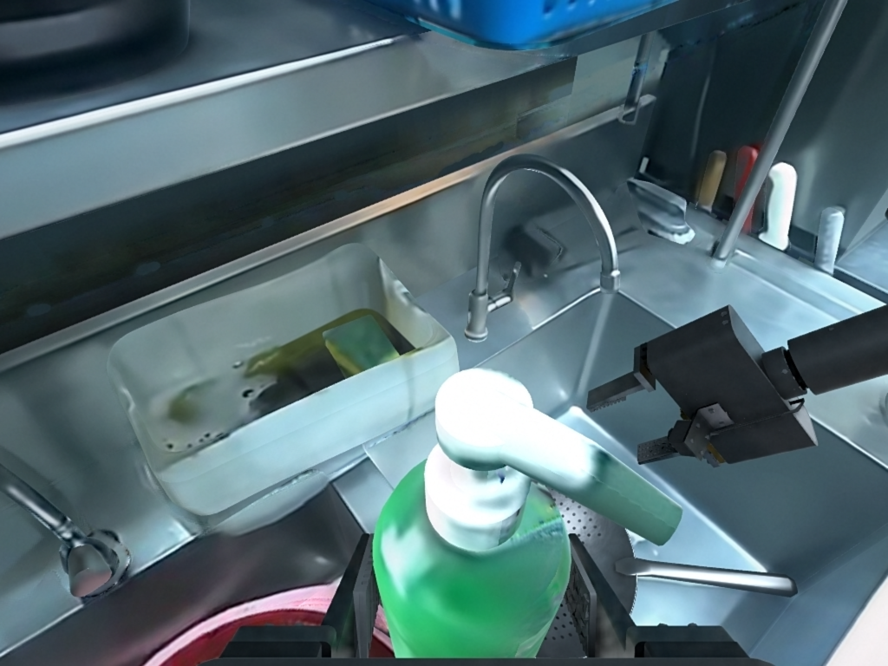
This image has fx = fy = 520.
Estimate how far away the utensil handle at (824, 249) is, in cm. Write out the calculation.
Physical size ≈ 8.8 cm
Edge pixels: (815, 268), (842, 215)
Apparent size = sqrt((842 - 815)^2 + (268 - 215)^2) = 59 px
Distance from the camera = focal length * physical size / apparent size = 520 * 8.8 / 59 = 77.6 cm
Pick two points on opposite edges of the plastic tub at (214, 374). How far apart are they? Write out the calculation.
Physical size ≈ 31.6 cm
Edge pixels: (138, 439), (420, 304)
Apparent size = sqrt((420 - 138)^2 + (439 - 304)^2) = 313 px
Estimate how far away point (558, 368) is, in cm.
88.8
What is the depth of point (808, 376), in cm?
40.2
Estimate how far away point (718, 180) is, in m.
0.874
